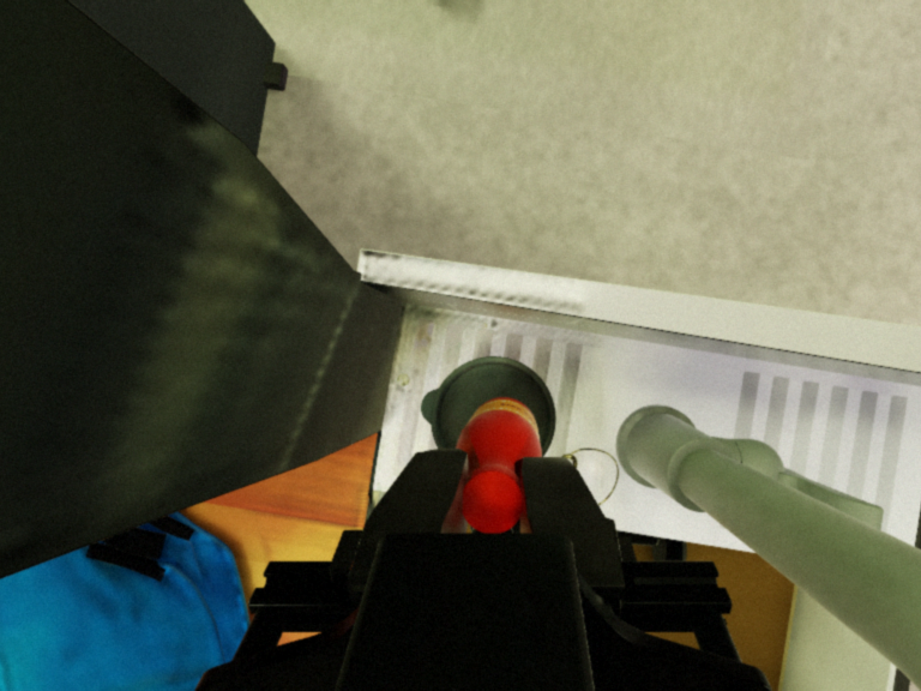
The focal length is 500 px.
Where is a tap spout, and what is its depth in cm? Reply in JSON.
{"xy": [802, 541], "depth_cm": 13.8}
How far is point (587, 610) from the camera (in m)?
0.078
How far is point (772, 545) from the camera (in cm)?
15.0
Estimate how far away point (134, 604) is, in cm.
29.4
